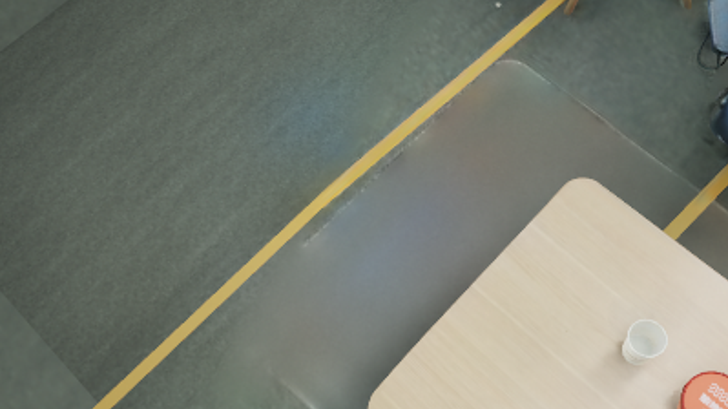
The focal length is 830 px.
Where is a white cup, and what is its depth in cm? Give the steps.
Location: (646, 336)
Edge pixels: (629, 328), (656, 355)
Size in the image = sqrt((656 - 629)^2 + (355 - 328)^2) = 38 px
Real size: about 7.6 cm
Distance from the camera = focal length * real size / size in the image = 830 * 7.6 / 38 = 166.0 cm
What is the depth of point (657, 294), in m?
1.672
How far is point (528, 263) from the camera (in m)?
1.710
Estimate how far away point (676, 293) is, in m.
1.672
